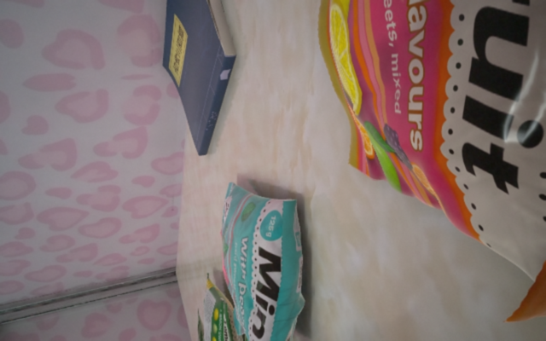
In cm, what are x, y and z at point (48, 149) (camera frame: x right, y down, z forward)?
(-30.1, -2.8, 64.4)

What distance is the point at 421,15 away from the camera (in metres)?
0.120

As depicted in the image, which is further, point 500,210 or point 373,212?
point 373,212

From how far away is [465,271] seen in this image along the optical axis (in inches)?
6.93

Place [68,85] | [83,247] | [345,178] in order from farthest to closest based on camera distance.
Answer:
[83,247] → [68,85] → [345,178]

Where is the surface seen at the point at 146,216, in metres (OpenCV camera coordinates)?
(-0.226, 0.081, 0.857)

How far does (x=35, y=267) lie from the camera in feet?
2.901

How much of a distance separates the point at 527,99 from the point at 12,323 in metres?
1.095

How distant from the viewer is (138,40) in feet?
1.781

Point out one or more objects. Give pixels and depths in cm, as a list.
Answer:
- dark blue thin book (205,45): 42.4 cm
- teal snack bag (262,282): 31.4 cm

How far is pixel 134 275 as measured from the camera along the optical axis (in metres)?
1.047

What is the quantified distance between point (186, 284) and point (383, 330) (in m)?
0.690

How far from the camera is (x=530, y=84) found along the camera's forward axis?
0.330 ft

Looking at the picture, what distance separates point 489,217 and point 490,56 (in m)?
0.041

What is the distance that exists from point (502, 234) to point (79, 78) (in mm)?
539

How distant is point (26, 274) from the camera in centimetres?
89.6

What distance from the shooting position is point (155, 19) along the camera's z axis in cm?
52.6

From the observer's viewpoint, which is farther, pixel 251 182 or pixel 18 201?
pixel 18 201
